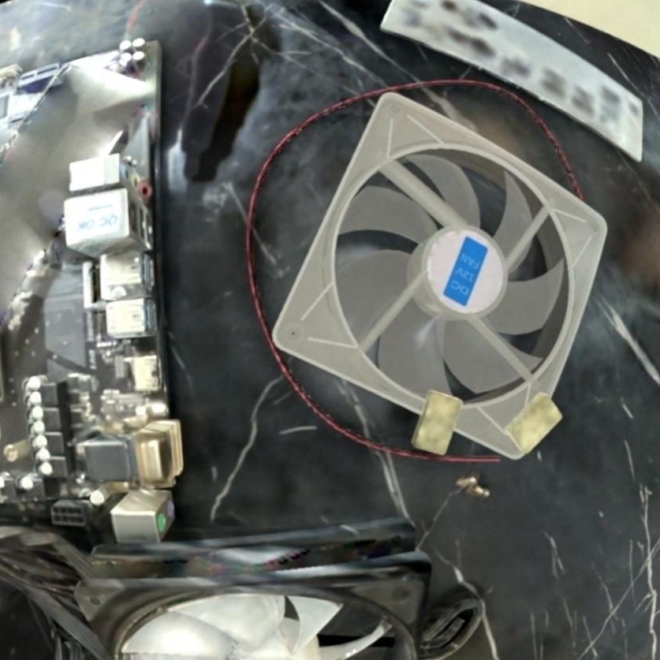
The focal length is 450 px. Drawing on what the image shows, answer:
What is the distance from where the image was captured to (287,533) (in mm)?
142

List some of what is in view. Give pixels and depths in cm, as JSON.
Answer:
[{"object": "grey computer fan", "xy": [326, 306], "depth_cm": 17.2}, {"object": "motherboard", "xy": [46, 185], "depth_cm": 17.6}, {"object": "white bladed black fan", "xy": [174, 603], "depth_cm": 11.6}]

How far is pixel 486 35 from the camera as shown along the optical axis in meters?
0.202

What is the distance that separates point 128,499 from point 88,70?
20.9 cm

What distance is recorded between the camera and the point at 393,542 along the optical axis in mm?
147

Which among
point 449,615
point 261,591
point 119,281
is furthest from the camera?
point 449,615

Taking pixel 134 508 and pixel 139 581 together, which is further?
pixel 134 508

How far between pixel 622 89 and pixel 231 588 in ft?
1.072

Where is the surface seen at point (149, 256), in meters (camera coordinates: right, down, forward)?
(-0.076, -0.033, 0.180)

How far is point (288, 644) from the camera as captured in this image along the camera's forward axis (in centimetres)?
13.5

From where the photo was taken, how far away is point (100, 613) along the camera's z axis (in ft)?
0.382

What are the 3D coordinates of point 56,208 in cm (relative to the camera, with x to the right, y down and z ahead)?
(-12.4, -6.0, 17.6)

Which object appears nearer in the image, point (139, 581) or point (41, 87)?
point (139, 581)

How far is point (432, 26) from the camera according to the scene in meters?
0.200

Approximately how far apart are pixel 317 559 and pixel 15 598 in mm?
163

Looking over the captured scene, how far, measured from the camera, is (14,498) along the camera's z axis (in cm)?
17.2

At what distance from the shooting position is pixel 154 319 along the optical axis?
18.1cm

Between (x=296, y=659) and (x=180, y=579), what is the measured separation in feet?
0.179
